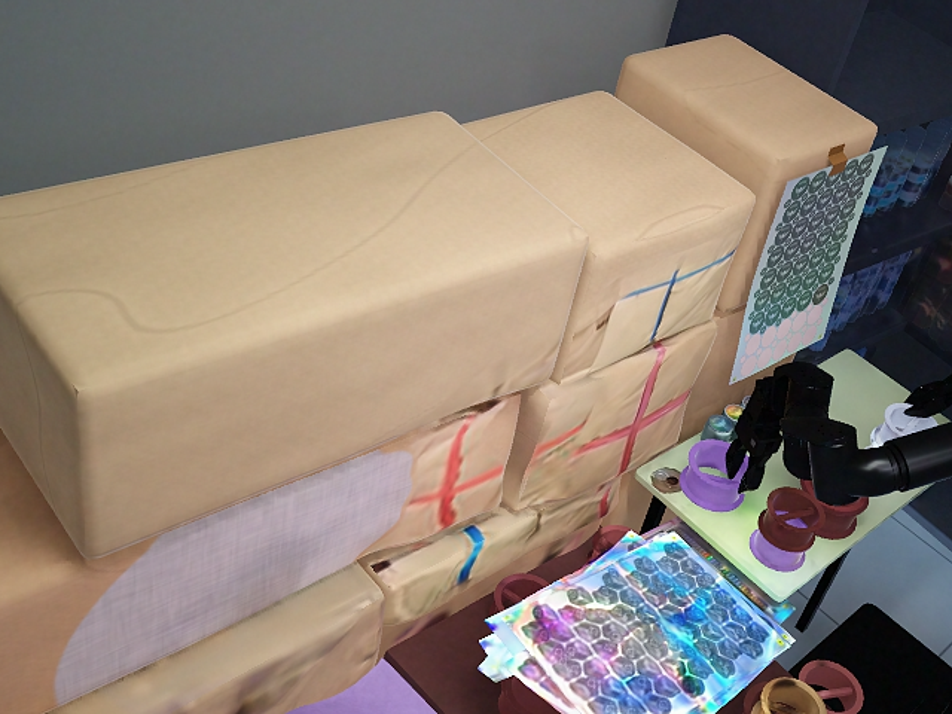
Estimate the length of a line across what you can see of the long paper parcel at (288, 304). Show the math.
Real size: about 51.1 cm
Edges: (257, 145), (321, 468)
Apparent size = sqrt((321 - 257)^2 + (468 - 145)^2) = 329 px
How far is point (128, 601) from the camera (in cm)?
173.2
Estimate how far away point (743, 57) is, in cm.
245.5
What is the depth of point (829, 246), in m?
2.458
